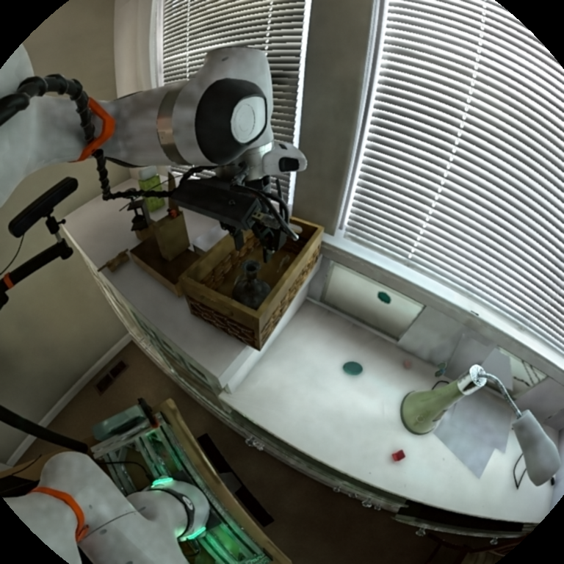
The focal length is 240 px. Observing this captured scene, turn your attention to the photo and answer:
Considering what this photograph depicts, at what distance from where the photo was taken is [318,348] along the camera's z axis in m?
0.717

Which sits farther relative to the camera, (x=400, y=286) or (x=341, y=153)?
(x=400, y=286)

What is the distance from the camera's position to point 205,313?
0.476 meters

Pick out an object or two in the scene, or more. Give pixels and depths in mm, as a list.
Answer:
- leaning paper sheet (427, 333): 633 mm
- green desk lamp (422, 406): 508 mm

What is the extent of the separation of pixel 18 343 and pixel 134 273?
1095 millimetres

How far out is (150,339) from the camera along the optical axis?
36.76 inches

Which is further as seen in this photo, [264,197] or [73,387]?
[73,387]

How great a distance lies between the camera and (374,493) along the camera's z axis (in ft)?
1.599

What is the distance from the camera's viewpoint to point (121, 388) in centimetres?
129.7

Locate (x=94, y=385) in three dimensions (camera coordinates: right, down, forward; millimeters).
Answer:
(-1334, 733, 1260)

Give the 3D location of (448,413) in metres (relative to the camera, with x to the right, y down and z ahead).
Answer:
(0.516, 0.409, 0.554)

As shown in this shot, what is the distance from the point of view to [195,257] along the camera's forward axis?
23.01 inches

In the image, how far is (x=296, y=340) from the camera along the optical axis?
0.733m

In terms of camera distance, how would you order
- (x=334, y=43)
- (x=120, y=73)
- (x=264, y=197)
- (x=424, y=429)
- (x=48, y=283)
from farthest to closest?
(x=48, y=283)
(x=120, y=73)
(x=424, y=429)
(x=334, y=43)
(x=264, y=197)

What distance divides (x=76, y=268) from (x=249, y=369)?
1145mm

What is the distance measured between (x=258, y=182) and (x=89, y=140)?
0.740 feet

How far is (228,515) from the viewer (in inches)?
15.30

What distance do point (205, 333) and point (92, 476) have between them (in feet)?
1.183
